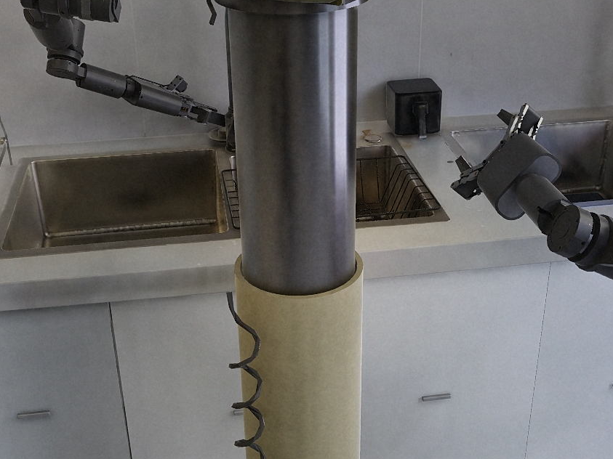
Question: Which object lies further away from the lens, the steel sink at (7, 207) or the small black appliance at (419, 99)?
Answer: The small black appliance is farther.

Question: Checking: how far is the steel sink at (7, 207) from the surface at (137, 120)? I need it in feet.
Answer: ~1.3ft

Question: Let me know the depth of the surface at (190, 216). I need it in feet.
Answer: The camera is 6.1ft from the surface at (190, 216).

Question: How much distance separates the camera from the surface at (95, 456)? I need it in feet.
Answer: Maybe 5.0ft.

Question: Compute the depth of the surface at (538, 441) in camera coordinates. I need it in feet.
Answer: Somewhere near 5.5ft.

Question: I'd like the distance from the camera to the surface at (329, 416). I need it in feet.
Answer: It's roughly 3.5ft from the lens.

